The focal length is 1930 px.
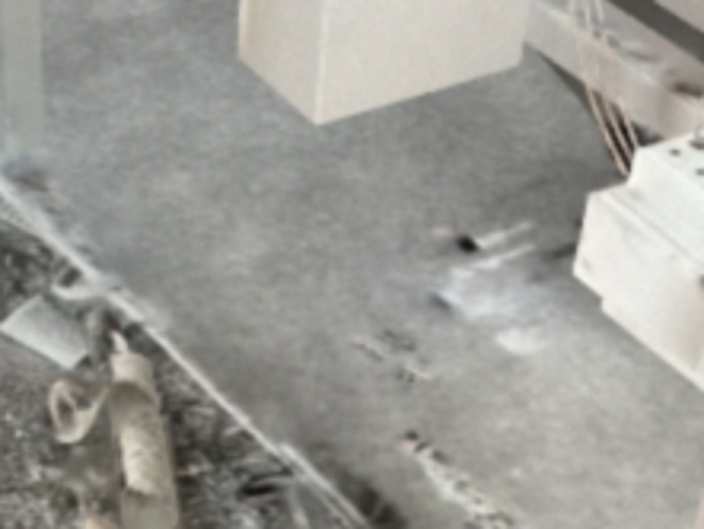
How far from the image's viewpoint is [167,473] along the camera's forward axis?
4.500 feet

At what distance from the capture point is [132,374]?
141.8 cm

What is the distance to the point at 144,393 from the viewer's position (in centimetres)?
141.0

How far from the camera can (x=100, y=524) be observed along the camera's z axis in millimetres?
1329

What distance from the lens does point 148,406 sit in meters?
1.403

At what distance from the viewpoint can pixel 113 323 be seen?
1.457m

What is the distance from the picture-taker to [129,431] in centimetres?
138.5
